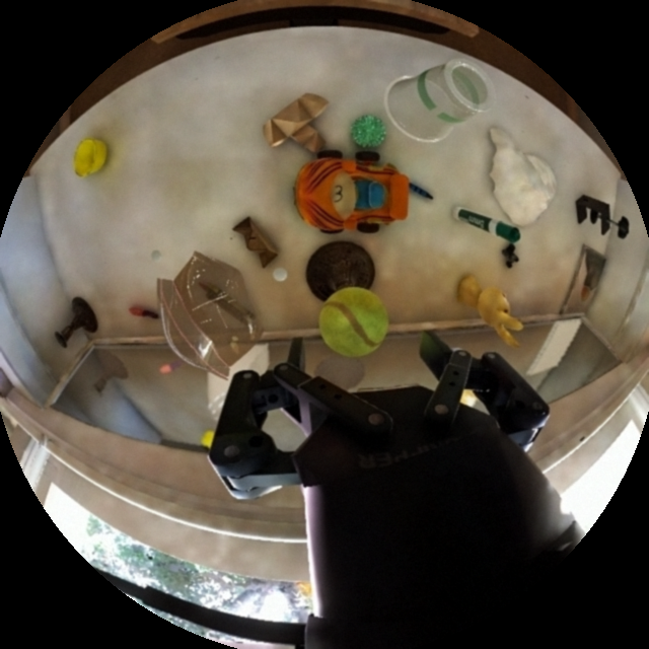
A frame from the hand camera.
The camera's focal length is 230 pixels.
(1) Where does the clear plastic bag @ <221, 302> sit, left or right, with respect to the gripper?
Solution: left
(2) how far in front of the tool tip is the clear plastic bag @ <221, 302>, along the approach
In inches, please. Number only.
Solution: 3.7
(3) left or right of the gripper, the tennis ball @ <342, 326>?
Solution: left
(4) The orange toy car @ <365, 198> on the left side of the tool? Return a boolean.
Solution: false
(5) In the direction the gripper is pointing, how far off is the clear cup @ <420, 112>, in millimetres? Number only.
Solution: 59
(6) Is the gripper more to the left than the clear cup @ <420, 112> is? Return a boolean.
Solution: true
